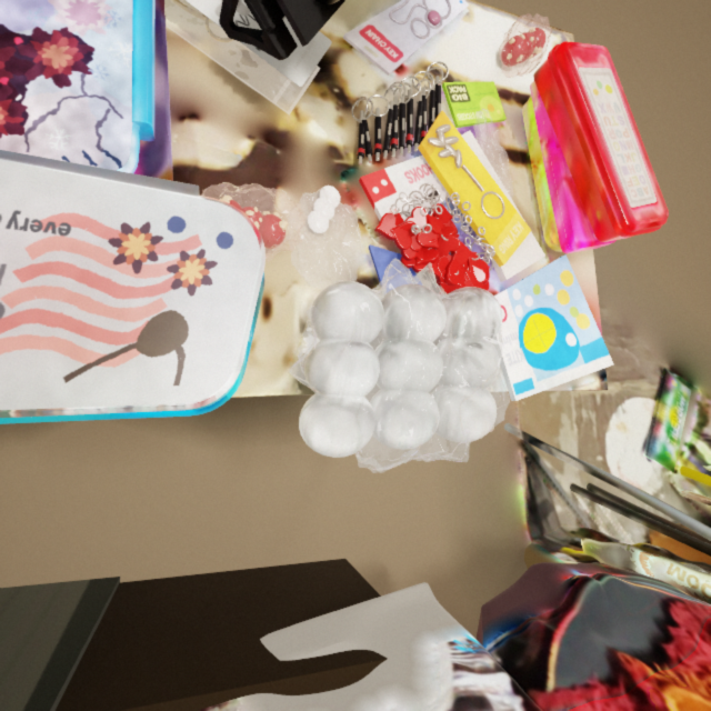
Input: What distance separates the red pencil box at (593, 132) from the camera?
Output: approx. 43 centimeters
Input: From where this photo was taken, how far away is the yellow keychain card at (444, 151)?
Output: approx. 46 centimeters
Input: Say the depth of the yellow-green magenta box at (541, 181).
Output: approx. 51 centimeters
Input: Distance between the surface at (91, 418) and the yellow keychain card at (444, 151) please
Output: approx. 41 centimeters
Input: If I'm looking through this camera, how far away is the surface at (16, 286)?
Output: approx. 23 centimeters
